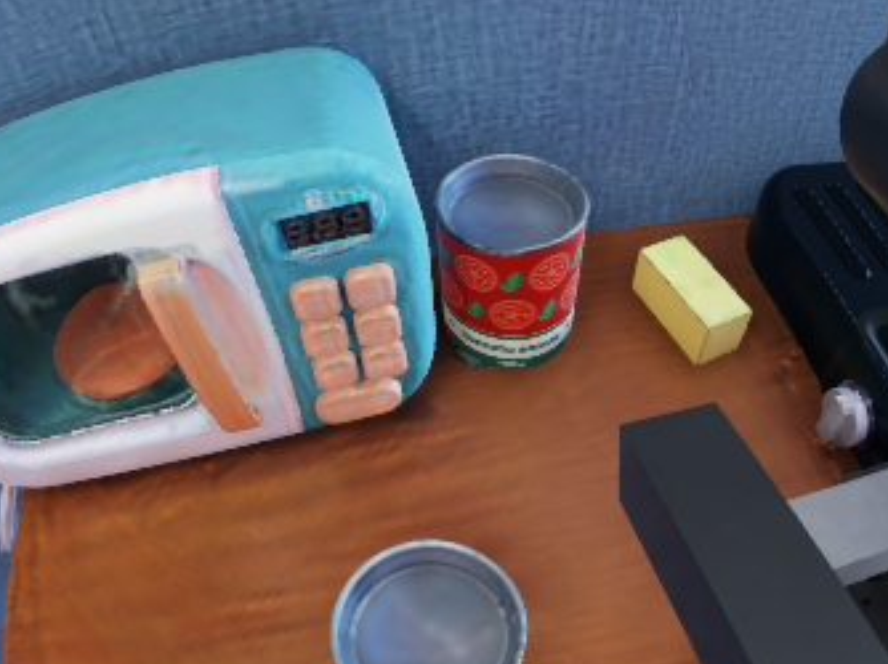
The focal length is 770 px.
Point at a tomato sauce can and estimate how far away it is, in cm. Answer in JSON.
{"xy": [503, 306], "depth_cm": 33.9}
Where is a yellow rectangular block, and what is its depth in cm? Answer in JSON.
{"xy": [705, 298], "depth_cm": 36.6}
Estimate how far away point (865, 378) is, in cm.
33.1
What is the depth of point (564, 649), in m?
0.30
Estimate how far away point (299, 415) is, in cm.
33.9
